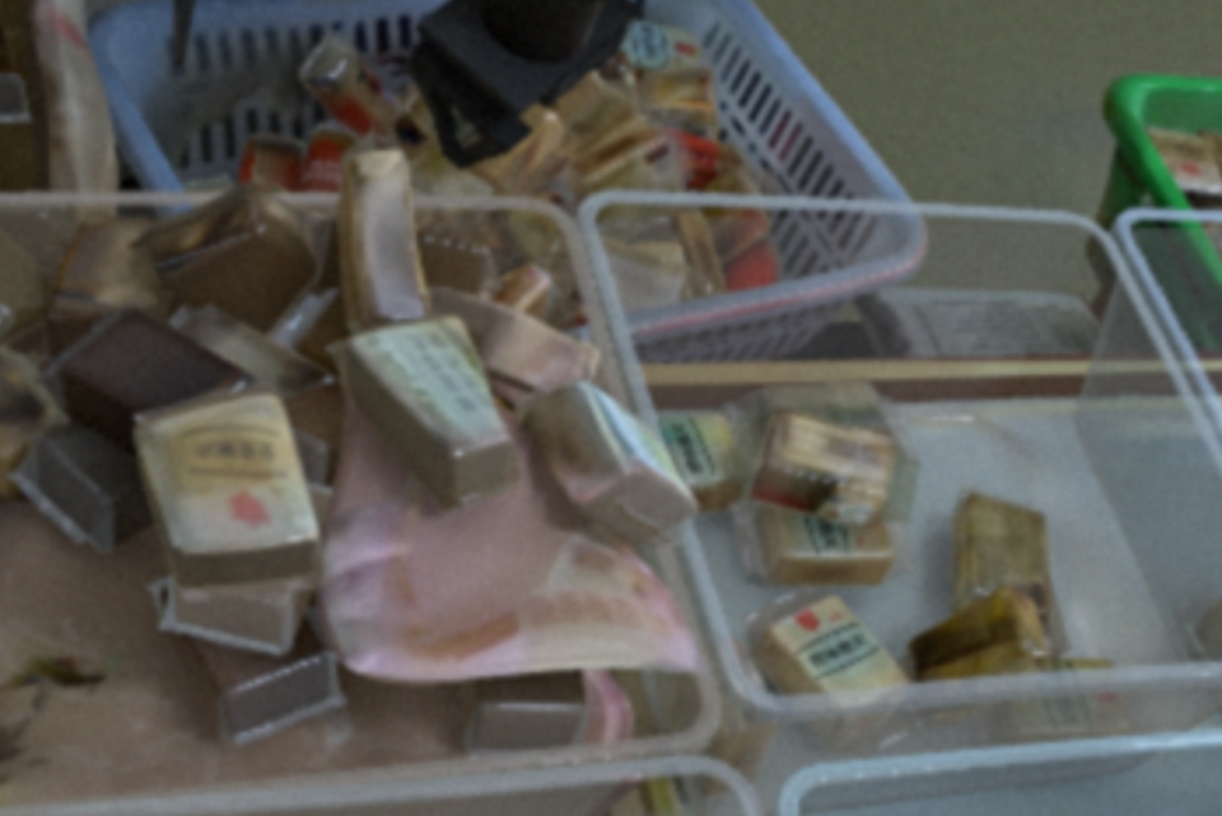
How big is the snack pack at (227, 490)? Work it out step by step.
Real size ≈ 7.9 cm
Edge pixels: (203, 394), (253, 594)
Apparent size = √((253 − 203)² + (594 − 394)²) = 206 px
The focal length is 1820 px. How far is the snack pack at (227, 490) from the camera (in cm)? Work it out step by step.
Depth = focal length × real size ÷ apparent size = 1820 × 7.9 ÷ 206 = 69.8 cm
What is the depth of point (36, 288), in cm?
75.5
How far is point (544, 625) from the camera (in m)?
0.676
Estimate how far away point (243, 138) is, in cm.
116.5
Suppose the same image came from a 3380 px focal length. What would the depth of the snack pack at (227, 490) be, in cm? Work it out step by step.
Depth = focal length × real size ÷ apparent size = 3380 × 7.9 ÷ 206 = 129.6 cm
